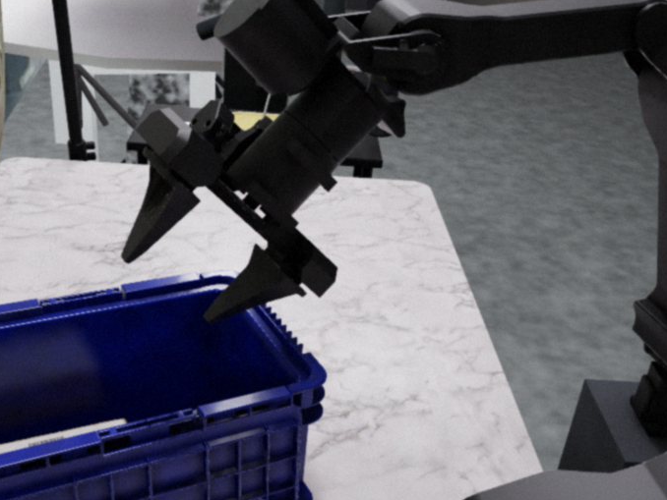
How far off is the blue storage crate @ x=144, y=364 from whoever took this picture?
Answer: 0.765 m
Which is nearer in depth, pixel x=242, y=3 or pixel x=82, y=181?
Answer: pixel x=242, y=3
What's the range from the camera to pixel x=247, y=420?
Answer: 0.609 m
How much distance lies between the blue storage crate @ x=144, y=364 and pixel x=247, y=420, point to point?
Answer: 0.193 m
